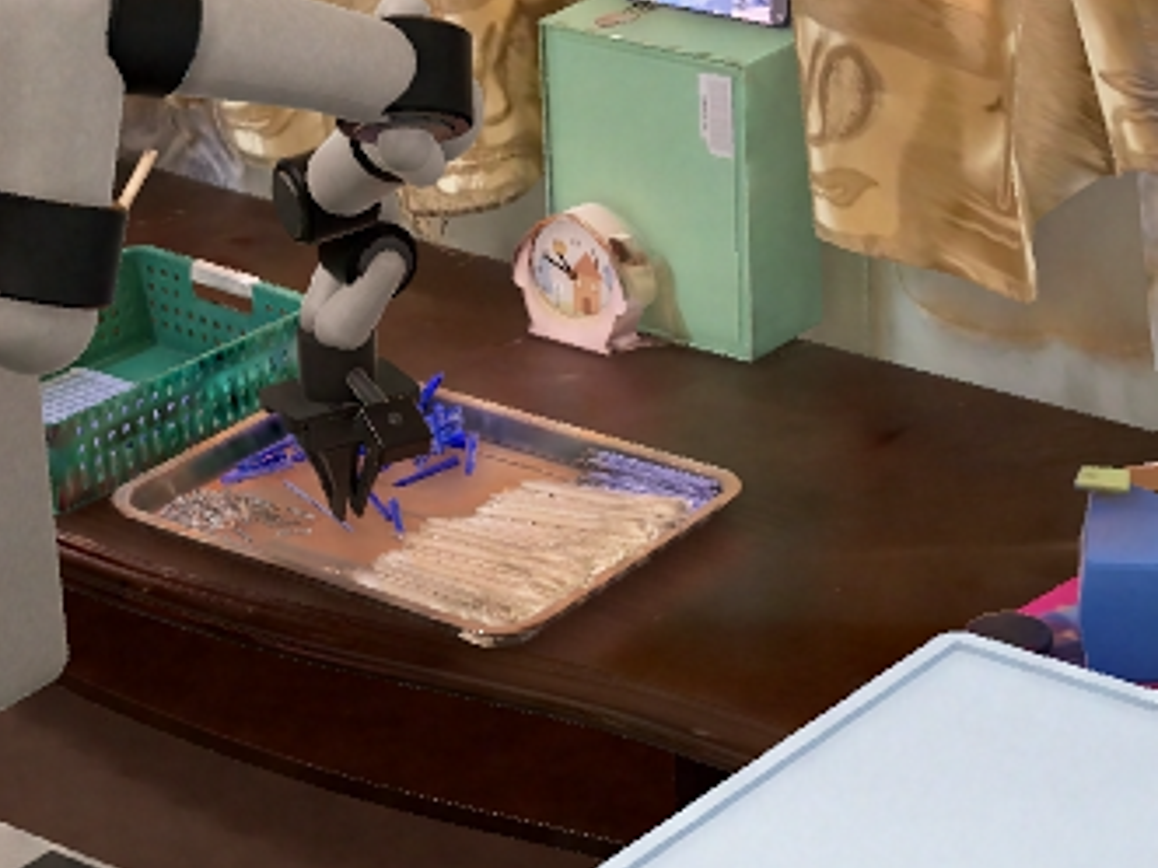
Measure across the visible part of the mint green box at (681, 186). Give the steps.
Physical size ≈ 26.6 cm
Opposite edges: (673, 7), (689, 346)
Size in pixels = sqrt((689 - 673)^2 + (346 - 7)^2) = 339 px
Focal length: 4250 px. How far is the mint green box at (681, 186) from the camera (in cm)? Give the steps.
Depth = focal length * physical size / size in pixels = 4250 * 26.6 / 339 = 333.5 cm
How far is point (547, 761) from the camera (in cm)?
309.0
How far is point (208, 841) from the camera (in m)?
3.324
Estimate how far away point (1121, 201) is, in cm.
314.8
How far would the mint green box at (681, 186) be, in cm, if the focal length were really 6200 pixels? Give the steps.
Depth = focal length * physical size / size in pixels = 6200 * 26.6 / 339 = 486.5 cm
